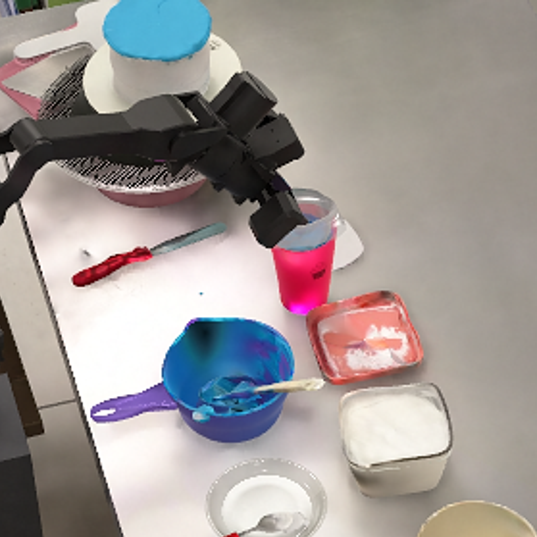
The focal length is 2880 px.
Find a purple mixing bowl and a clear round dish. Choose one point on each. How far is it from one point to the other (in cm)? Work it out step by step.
Purple mixing bowl: at (206, 362), depth ≈ 360.7 cm
Clear round dish: at (291, 491), depth ≈ 348.9 cm
Gap in the image plane ≈ 18.5 cm
Depth gap = 360.7 - 348.9 = 11.8 cm
Distance = √(gap in the image plane² + depth gap²) = √(18.5² + 11.8²) = 21.9 cm
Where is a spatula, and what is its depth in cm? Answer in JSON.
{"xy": [249, 391], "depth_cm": 351.9}
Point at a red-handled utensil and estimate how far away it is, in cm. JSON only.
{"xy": [266, 524], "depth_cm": 343.8}
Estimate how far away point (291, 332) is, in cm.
366.6
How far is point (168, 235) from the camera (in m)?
3.79
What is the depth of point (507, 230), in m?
3.76
